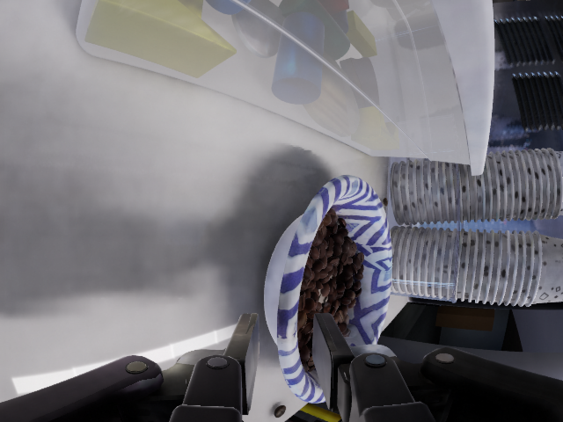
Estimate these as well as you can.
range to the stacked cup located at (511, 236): 9.0 in
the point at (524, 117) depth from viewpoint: 11.3 in
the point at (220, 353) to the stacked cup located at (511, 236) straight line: 12.4 in
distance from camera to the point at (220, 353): 2.8 in
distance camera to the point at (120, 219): 3.7 in
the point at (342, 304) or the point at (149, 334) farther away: the point at (342, 304)
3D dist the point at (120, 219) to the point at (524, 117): 19.7 in
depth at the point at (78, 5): 2.7 in
